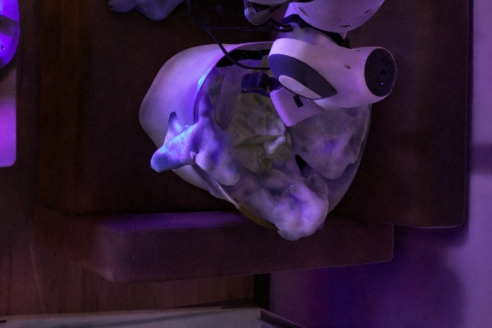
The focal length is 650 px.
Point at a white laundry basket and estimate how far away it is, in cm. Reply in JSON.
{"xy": [183, 77], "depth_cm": 127.2}
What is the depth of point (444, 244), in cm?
148.0
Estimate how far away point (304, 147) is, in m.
1.317
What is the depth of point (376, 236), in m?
1.498
